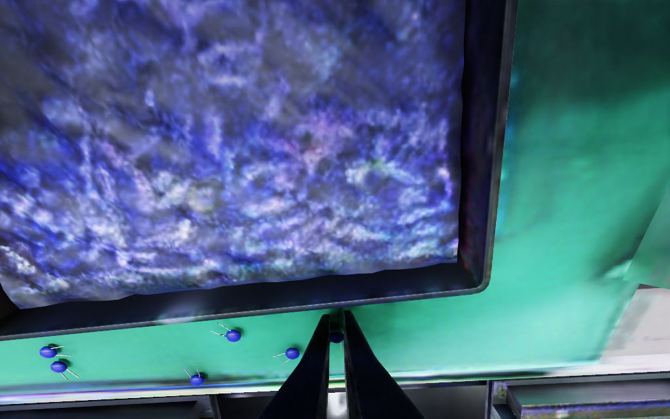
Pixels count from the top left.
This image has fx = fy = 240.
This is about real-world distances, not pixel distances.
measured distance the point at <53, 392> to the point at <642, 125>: 287mm.
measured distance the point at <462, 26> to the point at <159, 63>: 78mm.
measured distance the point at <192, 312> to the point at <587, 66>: 149mm.
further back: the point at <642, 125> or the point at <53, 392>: The point at <53, 392>.
